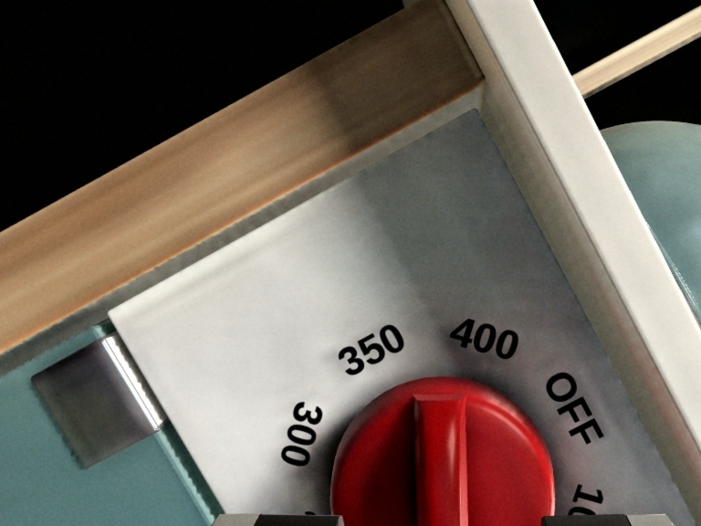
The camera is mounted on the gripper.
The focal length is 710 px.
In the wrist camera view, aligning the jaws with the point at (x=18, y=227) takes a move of 7.4 centimetres to the left and 3.9 centimetres up.
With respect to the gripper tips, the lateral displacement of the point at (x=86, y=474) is 6.5 centimetres to the left.
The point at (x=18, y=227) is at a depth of 12.3 centimetres.
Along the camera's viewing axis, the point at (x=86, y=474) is 13.0 centimetres out.
